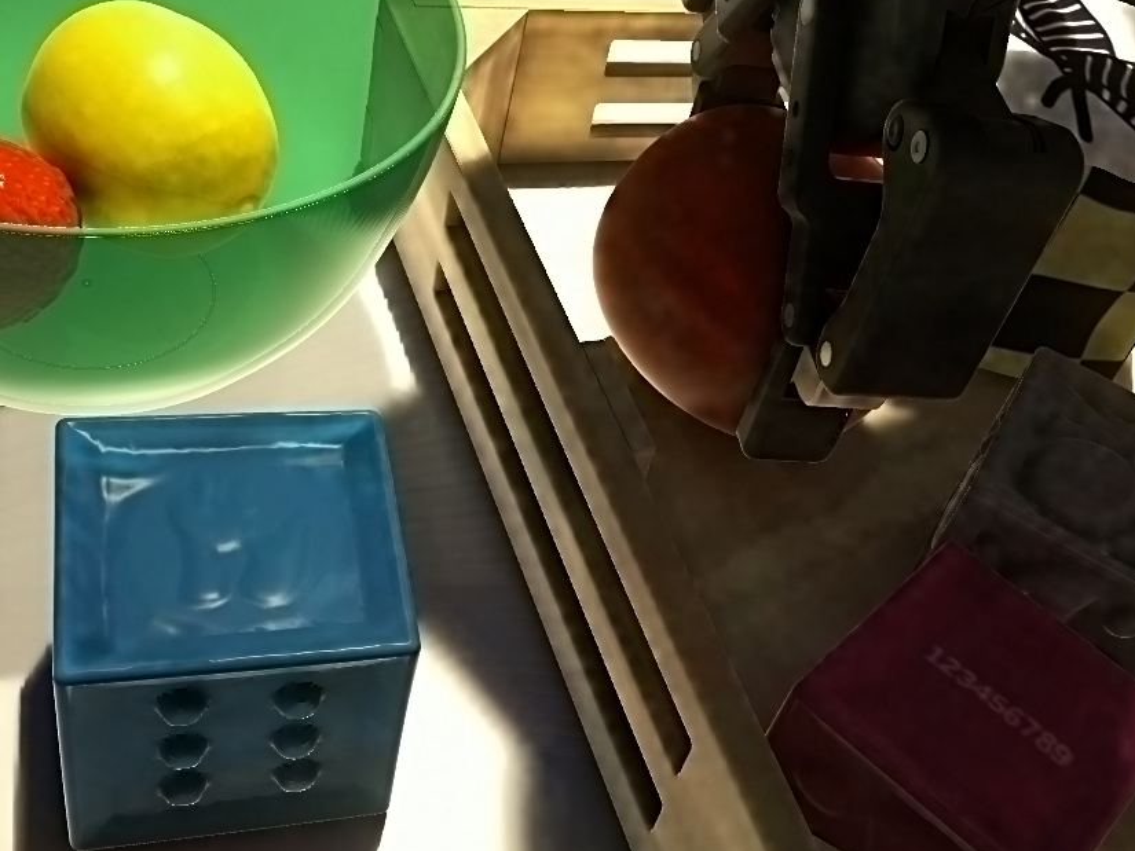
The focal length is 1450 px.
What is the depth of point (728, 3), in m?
0.312
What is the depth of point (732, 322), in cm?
30.6
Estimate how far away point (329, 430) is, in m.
0.260
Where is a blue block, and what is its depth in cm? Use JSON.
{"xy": [240, 613], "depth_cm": 23.1}
